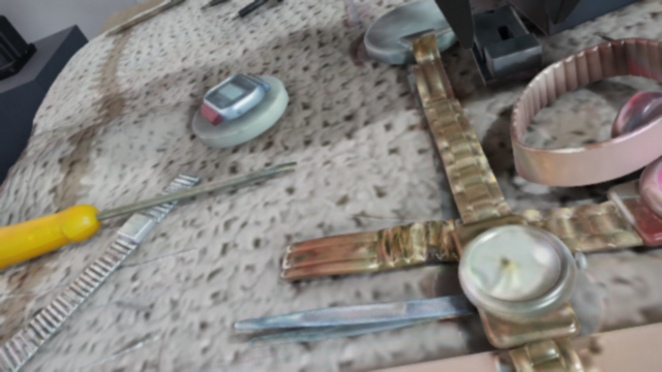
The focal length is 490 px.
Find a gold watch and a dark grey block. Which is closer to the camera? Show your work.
Gold watch: pixel (520, 286), depth ≈ 13.4 cm
Dark grey block: pixel (507, 51), depth ≈ 21.1 cm
Comparison: 13.4 < 21.1
Answer: gold watch
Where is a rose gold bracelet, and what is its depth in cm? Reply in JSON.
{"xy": [645, 110], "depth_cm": 14.3}
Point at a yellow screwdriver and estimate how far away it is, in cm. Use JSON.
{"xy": [19, 239], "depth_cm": 23.7}
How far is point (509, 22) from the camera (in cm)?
23.5
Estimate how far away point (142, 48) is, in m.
0.434
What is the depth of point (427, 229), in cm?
16.7
